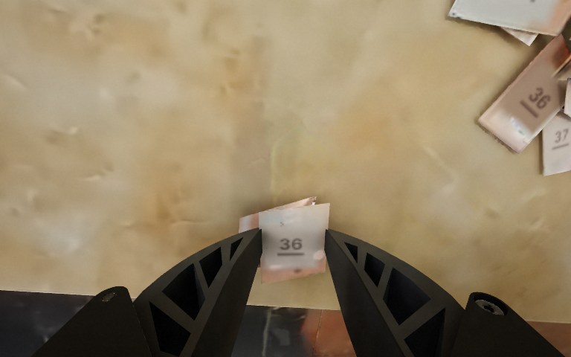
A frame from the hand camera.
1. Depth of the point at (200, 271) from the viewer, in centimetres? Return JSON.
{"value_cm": 7.2}
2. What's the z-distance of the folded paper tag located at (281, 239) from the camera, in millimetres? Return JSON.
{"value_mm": 112}
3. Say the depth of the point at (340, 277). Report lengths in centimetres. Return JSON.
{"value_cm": 8.7}
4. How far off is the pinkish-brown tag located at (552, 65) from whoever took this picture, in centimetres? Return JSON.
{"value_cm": 11.5}
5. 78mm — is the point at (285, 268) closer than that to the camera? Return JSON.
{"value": false}
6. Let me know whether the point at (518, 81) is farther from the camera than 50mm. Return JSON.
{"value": true}
